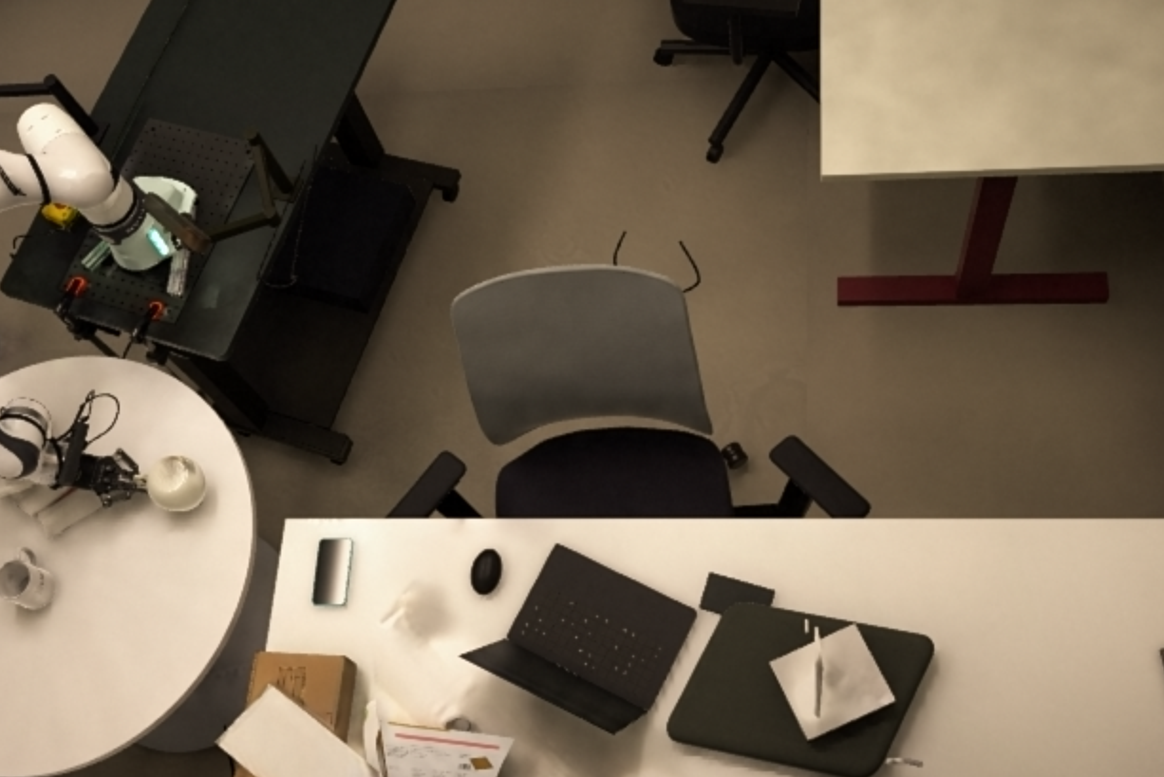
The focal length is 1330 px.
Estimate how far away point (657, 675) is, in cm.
242.5
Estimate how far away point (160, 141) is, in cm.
300.6
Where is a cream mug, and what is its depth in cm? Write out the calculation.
Location: (185, 481)
Edge pixels: (157, 460), (189, 508)
Apparent size = sqrt((189 - 157)^2 + (508 - 460)^2) = 58 px
Physical size ≈ 11.7 cm
Depth = focal length * physical size / apparent size = 1330 * 11.7 / 58 = 268.3 cm
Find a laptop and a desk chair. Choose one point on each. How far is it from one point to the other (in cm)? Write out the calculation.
Laptop: pixel (623, 625), depth ≈ 247.2 cm
Desk chair: pixel (513, 342), depth ≈ 251.4 cm
Gap in the image plane ≈ 56.7 cm
Depth gap = 251.4 - 247.2 = 4.2 cm
Straight-line distance = sqrt(gap in the image plane^2 + depth gap^2) = sqrt(56.7^2 + 4.2^2) = 56.9 cm
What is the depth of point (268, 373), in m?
3.583
